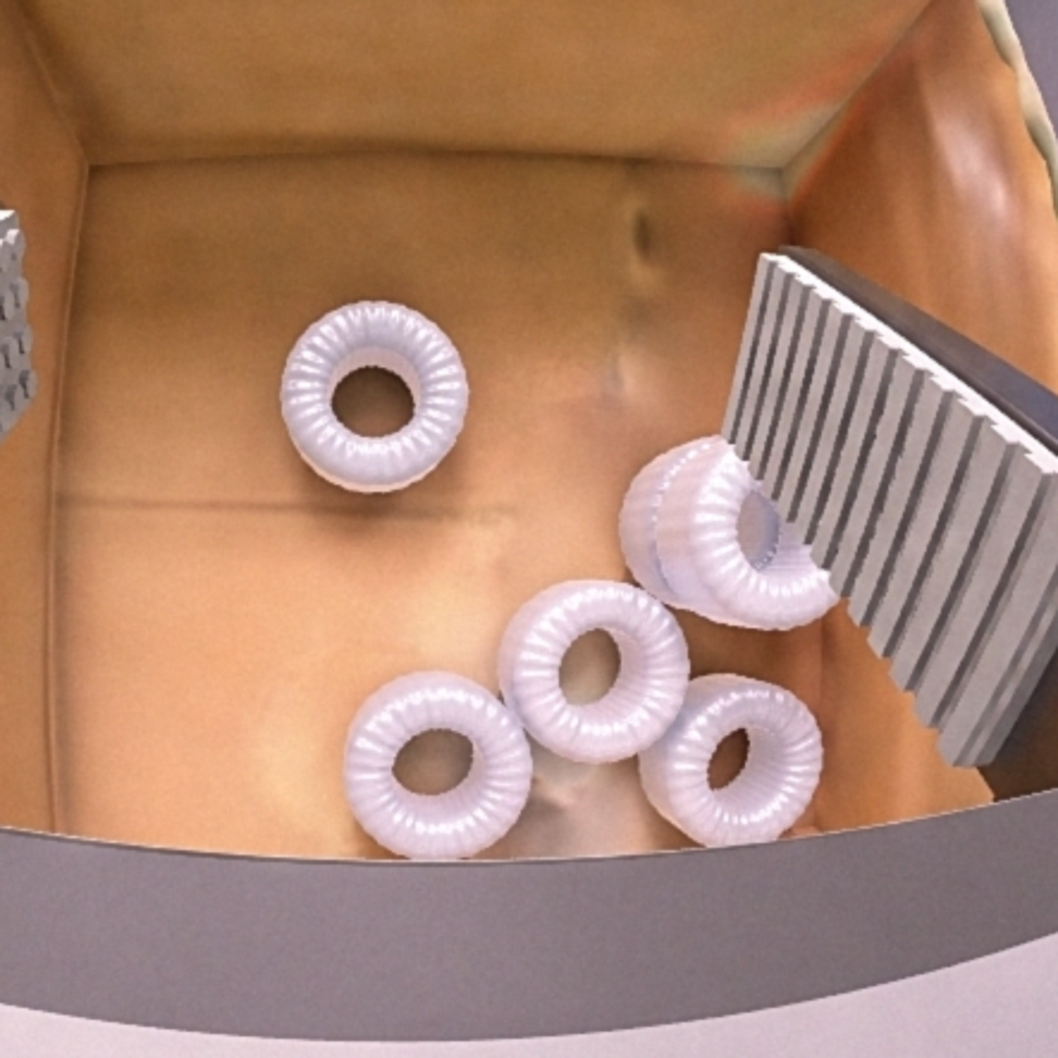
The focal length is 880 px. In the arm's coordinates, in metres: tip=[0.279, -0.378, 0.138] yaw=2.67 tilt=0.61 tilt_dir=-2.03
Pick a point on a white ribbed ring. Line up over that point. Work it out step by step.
White ribbed ring: pixel (402, 459)
Where the gripper would land: (363, 471)
Gap right in the image ≈ 0.012 m
Gap up in the image ≈ 0.005 m
Image right, in the arm's axes = (cos(yaw), sin(yaw)) = (cos(2.67), sin(2.67)) = (-0.891, 0.454)
Image up, in the arm's axes = (-sin(yaw), cos(yaw)) = (-0.454, -0.891)
Move = gap right × image right + gap up × image up = 0.012 × (-0.891, 0.454) + 0.005 × (-0.454, -0.891) = (-0.013, 0.001) m
Goal = tip + move = (0.279, -0.378) + (-0.013, 0.001) = (0.266, -0.377) m
Distance to move = √((-0.013)² + 0.001²) = 0.013 m
Lined up before moving (within 0.02 m)? 0.013 < 0.02, so yes
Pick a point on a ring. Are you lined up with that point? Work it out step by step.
Ring: pixel (674, 755)
Where the gripper would land: (363, 471)
Gap right in the image ≈ 0.113 m
Gap up in the image ≈ -0.096 m
Image right, in the arm's axes = (cos(yaw), sin(yaw)) = (cos(2.67), sin(2.67)) = (-0.891, 0.454)
Image up, in the arm's axes = (-sin(yaw), cos(yaw)) = (-0.454, -0.891)
Move = gap right × image right + gap up × image up = 0.113 × (-0.891, 0.454) + (-0.096) × (-0.454, -0.891) = (-0.057, 0.137) m
Goal = tip + move = (0.279, -0.378) + (-0.057, 0.137) = (0.222, -0.241) m
Distance to move = √((-0.057)² + 0.137²) = 0.148 m
Lined up (within 0.02 m)? 0.148 ≥ 0.02, so no
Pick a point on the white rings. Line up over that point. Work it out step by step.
White rings: pixel (385, 803)
Where the gripper would land: (363, 471)
Gap right in the image ≈ 0.011 m
Gap up in the image ≈ -0.112 m
Image right, in the arm's axes = (cos(yaw), sin(yaw)) = (cos(2.67), sin(2.67)) = (-0.891, 0.454)
Image up, in the arm's axes = (-sin(yaw), cos(yaw)) = (-0.454, -0.891)
Move = gap right × image right + gap up × image up = 0.011 × (-0.891, 0.454) + (-0.112) × (-0.454, -0.891) = (0.041, 0.105) m
Goal = tip + move = (0.279, -0.378) + (0.041, 0.105) = (0.320, -0.273) m
Distance to move = √(0.041² + 0.105²) = 0.113 m
Lined up before moving (within 0.02 m)? 0.113 ≥ 0.02, so no
